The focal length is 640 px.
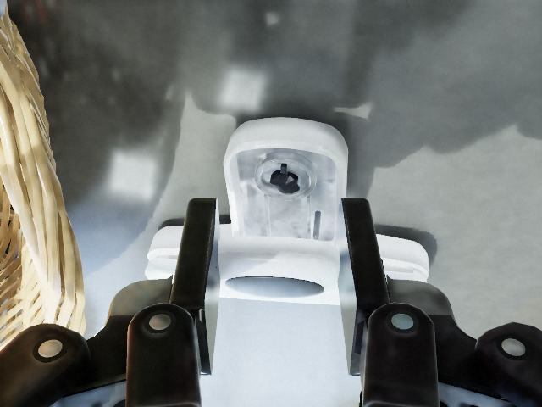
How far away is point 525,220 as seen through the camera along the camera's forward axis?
189 mm

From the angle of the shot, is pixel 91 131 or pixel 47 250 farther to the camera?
pixel 91 131

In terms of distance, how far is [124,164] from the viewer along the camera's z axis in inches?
7.48

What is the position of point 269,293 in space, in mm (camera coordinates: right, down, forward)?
(0, 22, 159)

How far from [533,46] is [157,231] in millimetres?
125

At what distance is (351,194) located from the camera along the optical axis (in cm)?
18.9

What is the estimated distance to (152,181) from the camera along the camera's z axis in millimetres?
194

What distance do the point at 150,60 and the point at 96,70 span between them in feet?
0.051

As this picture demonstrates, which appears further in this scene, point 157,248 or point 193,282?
point 157,248

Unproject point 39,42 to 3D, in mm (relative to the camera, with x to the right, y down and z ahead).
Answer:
(-58, -40, 162)

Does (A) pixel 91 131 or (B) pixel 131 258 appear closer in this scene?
(A) pixel 91 131

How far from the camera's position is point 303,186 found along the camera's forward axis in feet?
0.573

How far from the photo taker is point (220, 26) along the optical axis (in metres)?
0.153

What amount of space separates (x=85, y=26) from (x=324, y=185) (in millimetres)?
73

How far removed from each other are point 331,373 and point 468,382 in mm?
159

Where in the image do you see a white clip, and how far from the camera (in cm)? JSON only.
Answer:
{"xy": [290, 185], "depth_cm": 17.1}

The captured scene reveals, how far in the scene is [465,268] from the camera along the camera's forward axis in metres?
0.208

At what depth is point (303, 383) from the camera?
273 mm
